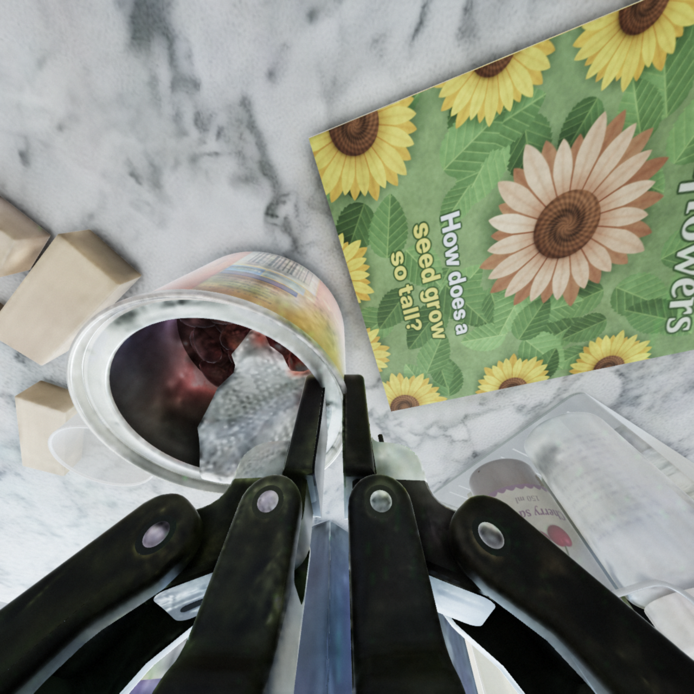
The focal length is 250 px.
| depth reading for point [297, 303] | 82 mm |
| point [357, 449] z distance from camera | 60 mm |
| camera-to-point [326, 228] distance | 113 mm |
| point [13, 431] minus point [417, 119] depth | 95 mm |
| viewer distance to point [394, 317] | 121 mm |
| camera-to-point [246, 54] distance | 85 mm |
